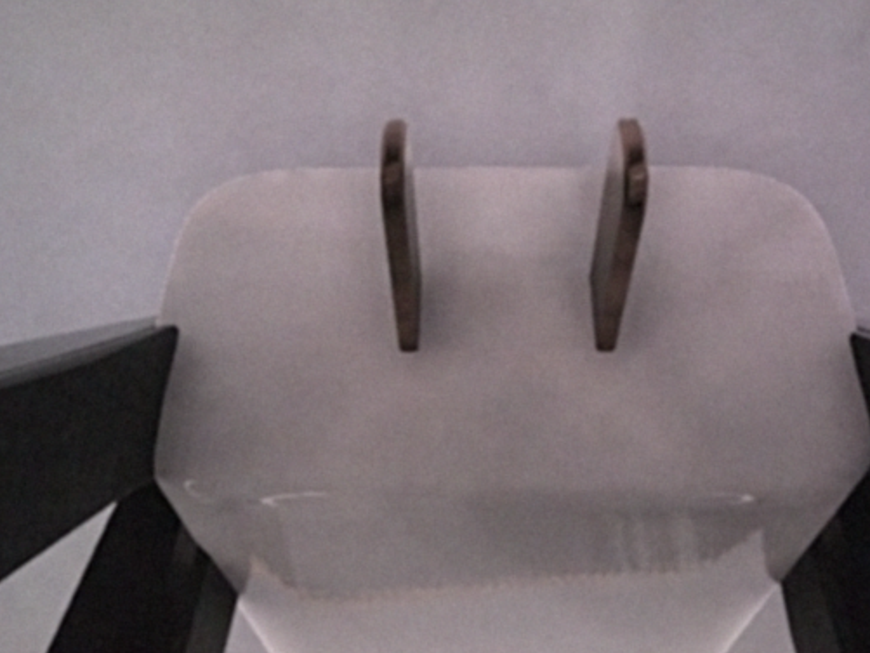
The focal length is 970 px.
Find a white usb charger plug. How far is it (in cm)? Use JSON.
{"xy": [514, 506], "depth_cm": 5.8}
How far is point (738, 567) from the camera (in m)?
0.067
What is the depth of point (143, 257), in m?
0.138
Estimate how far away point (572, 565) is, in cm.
6.6
